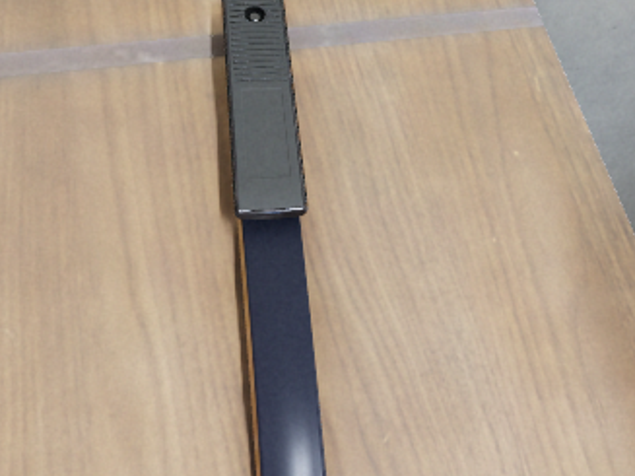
How far off is the spot at (164, 55) from whoever took this picture?
(A) 42 inches (B) 22 inches

B

How far off is the spot at (437, 333) from whoever took this picture?
(A) 18 inches (B) 40 inches

A

How far off is the spot at (115, 12) from whoever took this picture?
(A) 13 inches (B) 22 inches (C) 7 inches

B

How far off is the spot at (622, 12) from whoever took this picture?
(A) 20 inches (B) 71 inches (C) 37 inches

C

